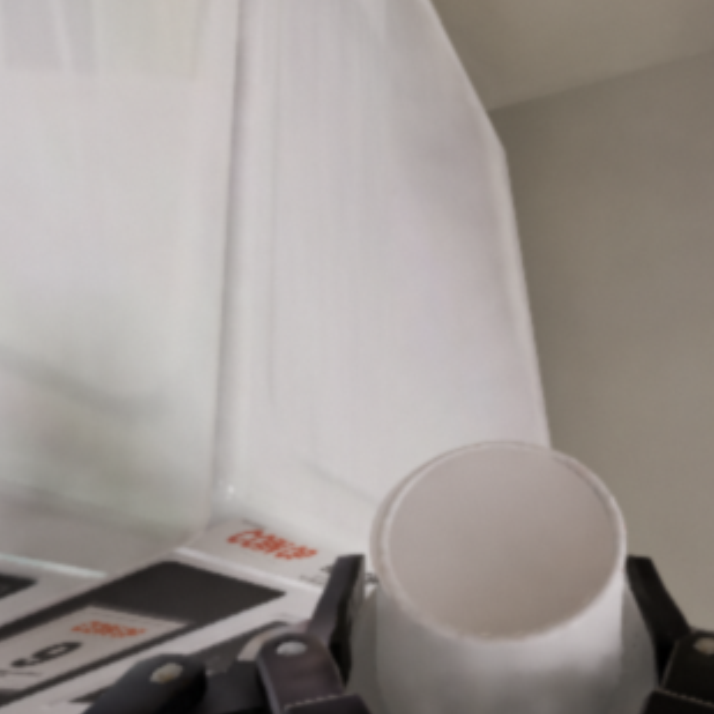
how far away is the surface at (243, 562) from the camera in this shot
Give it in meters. Roughly 0.42 m
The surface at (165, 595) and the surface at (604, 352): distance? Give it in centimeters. Roughly 81 cm
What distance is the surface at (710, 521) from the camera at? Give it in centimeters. Roughly 102 cm
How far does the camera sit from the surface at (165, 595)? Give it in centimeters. Roughly 44 cm
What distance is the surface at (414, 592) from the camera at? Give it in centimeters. Roughly 15 cm
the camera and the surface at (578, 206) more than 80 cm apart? Yes
